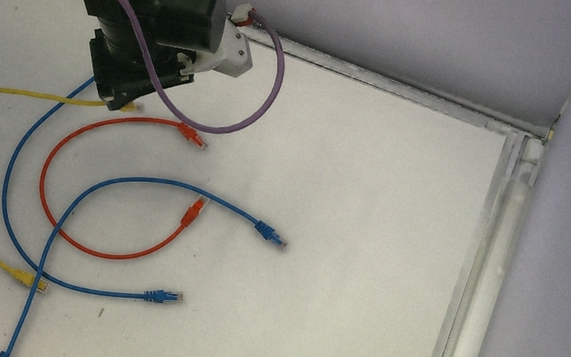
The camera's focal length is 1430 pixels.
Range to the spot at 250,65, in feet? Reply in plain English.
Close to 4.8 ft.
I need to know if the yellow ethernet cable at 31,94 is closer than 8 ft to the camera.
Yes
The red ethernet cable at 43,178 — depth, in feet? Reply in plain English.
5.3 ft or so.
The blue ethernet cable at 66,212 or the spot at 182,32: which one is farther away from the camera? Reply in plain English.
Probably the blue ethernet cable at 66,212.
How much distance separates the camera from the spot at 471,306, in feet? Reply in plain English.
Depth: 5.3 ft.
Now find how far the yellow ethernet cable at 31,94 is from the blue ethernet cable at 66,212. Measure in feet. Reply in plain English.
Roughly 0.5 ft.
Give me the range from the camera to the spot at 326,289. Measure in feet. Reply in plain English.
That's 5.3 ft.
